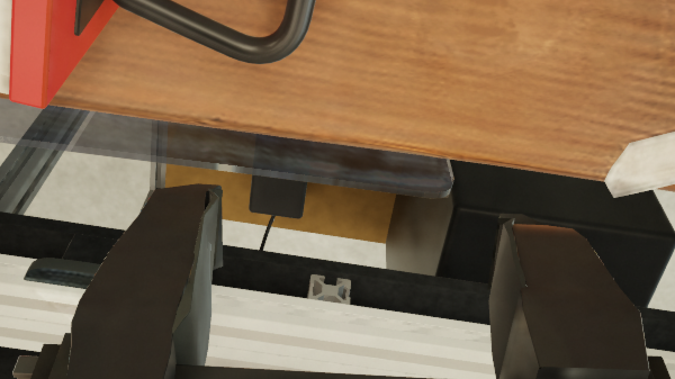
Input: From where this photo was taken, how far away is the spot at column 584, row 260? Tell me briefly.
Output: That's 128 mm.
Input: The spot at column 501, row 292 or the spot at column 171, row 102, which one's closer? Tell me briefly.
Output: The spot at column 501, row 292, by the look of it.
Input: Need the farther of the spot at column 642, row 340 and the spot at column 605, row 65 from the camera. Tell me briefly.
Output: The spot at column 605, row 65 is further away.
